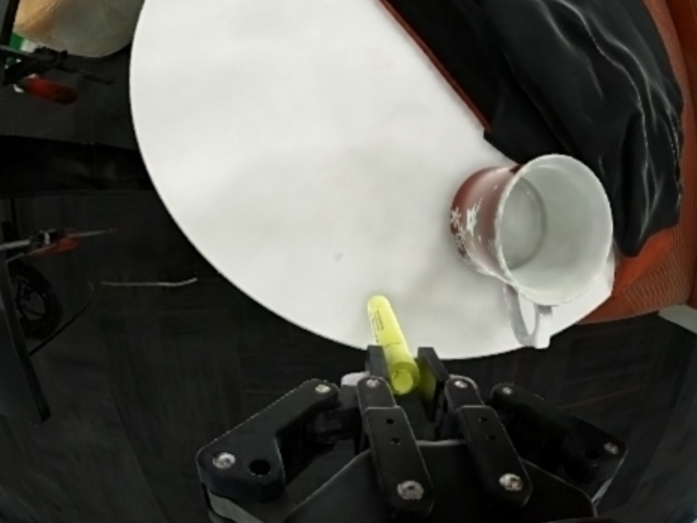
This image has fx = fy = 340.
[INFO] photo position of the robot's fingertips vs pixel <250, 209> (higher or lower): Lower
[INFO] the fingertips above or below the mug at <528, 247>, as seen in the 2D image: Below
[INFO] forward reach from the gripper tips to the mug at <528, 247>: 11 cm
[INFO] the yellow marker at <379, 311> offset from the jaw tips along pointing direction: 6 cm
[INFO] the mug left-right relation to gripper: Right
